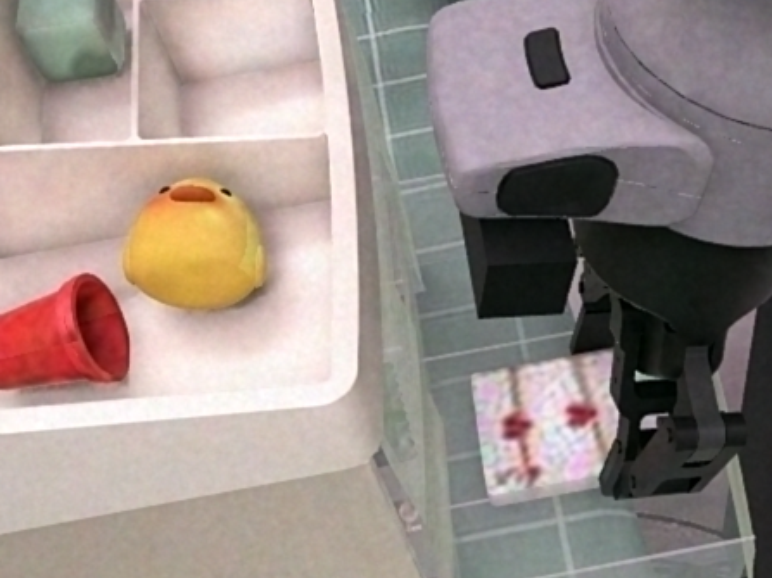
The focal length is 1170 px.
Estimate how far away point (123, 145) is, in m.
0.314
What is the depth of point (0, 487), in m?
0.282
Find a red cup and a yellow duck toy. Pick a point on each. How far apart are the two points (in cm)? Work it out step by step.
Red cup: pixel (68, 342), depth ≈ 29.7 cm
Yellow duck toy: pixel (196, 249), depth ≈ 30.4 cm
Offset across the image ≈ 3.9 cm
Depth offset = 30.4 - 29.7 = 0.7 cm
Straight-line distance = sqrt(offset across the image^2 + depth offset^2) = sqrt(3.9^2 + 0.7^2) = 4.0 cm
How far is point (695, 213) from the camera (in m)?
0.316
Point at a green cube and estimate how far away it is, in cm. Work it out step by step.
Location: (76, 7)
Edge pixels: (17, 33), (124, 17)
Size in pixels = sqrt((124 - 17)^2 + (33 - 17)^2) = 108 px
True size ≈ 3.5 cm
Distance = focal length * true size / size in pixels = 1170 * 3.5 / 108 = 37.9 cm
